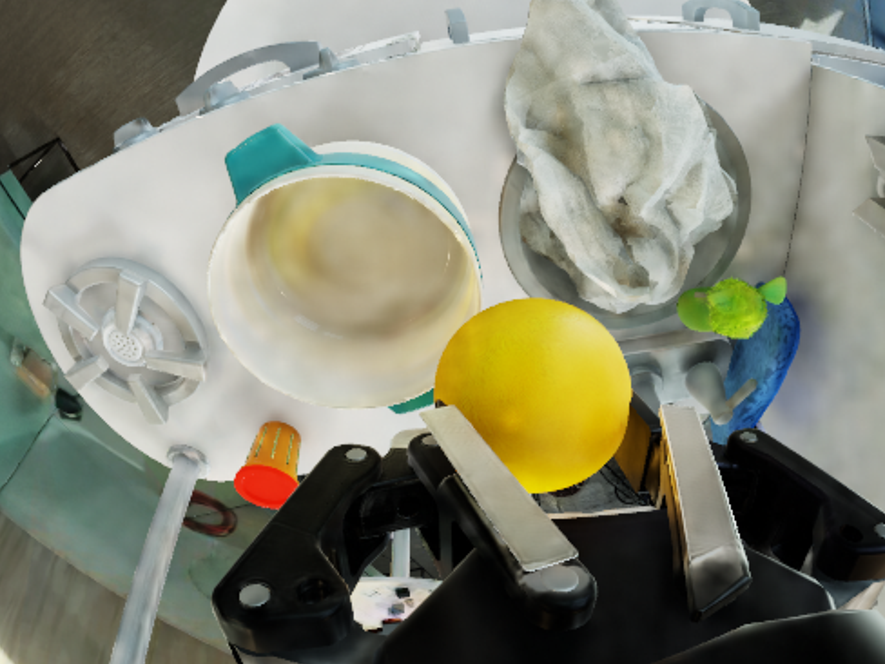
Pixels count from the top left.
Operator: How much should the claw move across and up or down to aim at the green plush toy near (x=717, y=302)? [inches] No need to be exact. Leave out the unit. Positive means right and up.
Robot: 5, 1
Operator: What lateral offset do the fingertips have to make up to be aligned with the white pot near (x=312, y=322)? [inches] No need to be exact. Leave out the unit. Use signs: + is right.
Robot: -4
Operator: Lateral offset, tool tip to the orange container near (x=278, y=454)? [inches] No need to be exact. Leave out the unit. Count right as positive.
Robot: -6
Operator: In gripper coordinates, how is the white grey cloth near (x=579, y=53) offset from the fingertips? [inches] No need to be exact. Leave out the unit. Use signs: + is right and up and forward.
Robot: 1, 6, 3
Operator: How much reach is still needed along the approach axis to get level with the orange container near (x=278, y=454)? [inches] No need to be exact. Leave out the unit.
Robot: 6
